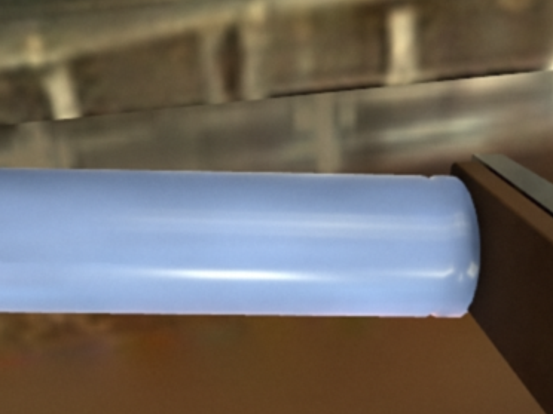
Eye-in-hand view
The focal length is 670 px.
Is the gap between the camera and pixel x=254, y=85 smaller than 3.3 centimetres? nope
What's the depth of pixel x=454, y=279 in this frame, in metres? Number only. 0.077
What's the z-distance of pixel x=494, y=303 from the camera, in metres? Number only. 0.073
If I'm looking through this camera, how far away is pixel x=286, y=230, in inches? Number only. 2.9
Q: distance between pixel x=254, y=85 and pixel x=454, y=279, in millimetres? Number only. 32
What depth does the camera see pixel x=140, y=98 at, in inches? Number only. 3.1
